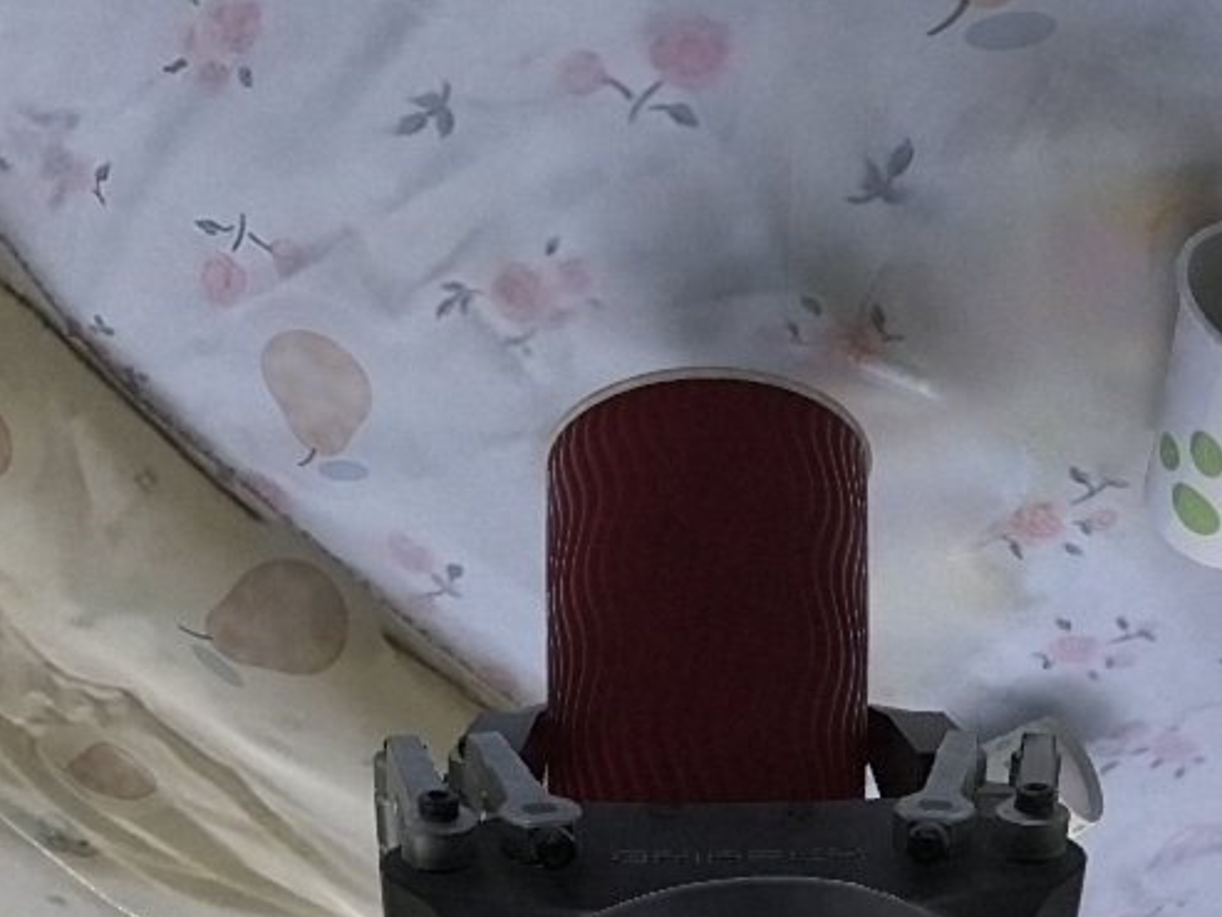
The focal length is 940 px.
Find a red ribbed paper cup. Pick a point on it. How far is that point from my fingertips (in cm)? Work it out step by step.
Where the fingertips would meet: at (705, 710), depth ≈ 22.2 cm
Red ribbed paper cup: at (675, 524), depth ≈ 19.6 cm
Forward = object depth - fingertip depth = 19.6 - 22.2 = -2.6 cm
Right of the fingertips ≈ -0.9 cm
Down from the fingertips ≈ -5.1 cm
Distance = √(forward² + right² + down²) = √((-2.6)² + (-0.9)² + (-5.1)²) = 5.8 cm
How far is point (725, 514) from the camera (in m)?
0.196
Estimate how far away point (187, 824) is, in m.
0.509
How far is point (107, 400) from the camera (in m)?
0.347
